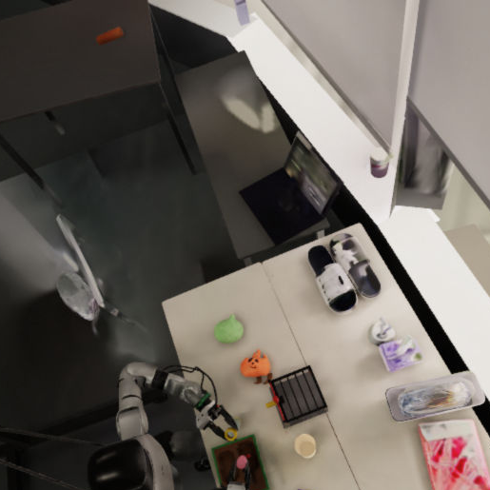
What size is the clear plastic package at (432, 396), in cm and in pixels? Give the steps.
True span ≈ 21.1 cm
Edges: (398, 403), (474, 388)
Apparent span = √((474 - 398)² + (403 - 388)²) = 77 px
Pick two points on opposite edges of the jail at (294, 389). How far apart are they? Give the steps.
True span ≈ 15.3 cm
Edges: (288, 373), (306, 419)
Apparent span = √((306 - 288)² + (419 - 373)²) = 49 px
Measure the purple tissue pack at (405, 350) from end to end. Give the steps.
True span ≈ 12.1 cm
Edges: (383, 359), (419, 346)
Apparent span = √((419 - 383)² + (359 - 346)²) = 38 px
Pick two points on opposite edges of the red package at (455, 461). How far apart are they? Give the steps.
True span ≈ 16.3 cm
Edges: (427, 468), (484, 455)
Apparent span = √((484 - 427)² + (468 - 455)²) = 58 px
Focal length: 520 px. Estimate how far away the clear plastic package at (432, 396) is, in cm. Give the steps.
Depth = focal length × true span / apparent span = 520 × 21.1 / 77 = 142.5 cm
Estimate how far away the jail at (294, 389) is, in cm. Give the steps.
Depth = focal length × true span / apparent span = 520 × 15.3 / 49 = 162.4 cm
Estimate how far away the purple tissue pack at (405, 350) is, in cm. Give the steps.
Depth = focal length × true span / apparent span = 520 × 12.1 / 38 = 165.6 cm
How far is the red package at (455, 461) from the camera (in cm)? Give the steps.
Depth = focal length × true span / apparent span = 520 × 16.3 / 58 = 146.1 cm
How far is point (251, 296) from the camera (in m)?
1.877
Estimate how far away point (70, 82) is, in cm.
255.0
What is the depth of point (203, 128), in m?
2.513
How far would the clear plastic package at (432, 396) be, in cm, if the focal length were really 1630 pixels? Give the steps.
Depth = focal length × true span / apparent span = 1630 × 21.1 / 77 = 446.7 cm
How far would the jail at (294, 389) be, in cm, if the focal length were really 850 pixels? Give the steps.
Depth = focal length × true span / apparent span = 850 × 15.3 / 49 = 265.4 cm
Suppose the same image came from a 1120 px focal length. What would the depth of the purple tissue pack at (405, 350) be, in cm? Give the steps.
Depth = focal length × true span / apparent span = 1120 × 12.1 / 38 = 356.6 cm
